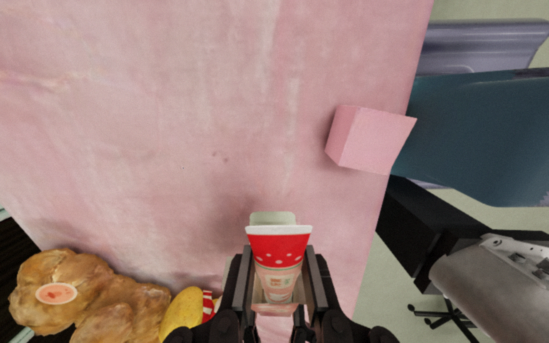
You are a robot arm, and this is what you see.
(1) how far is the pink cube block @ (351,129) off the gripper centerline, left or right?
Solution: Right 8.6 cm.
(2) Would a 8 cm advance of the TCP along its approach vector fall short of the pink cube block? Reply YES or NO.
Solution: YES.
(3) State the up/down offset of the pink cube block from the gripper's pointing line in the end effector's frame.
Solution: Up 6.1 cm.
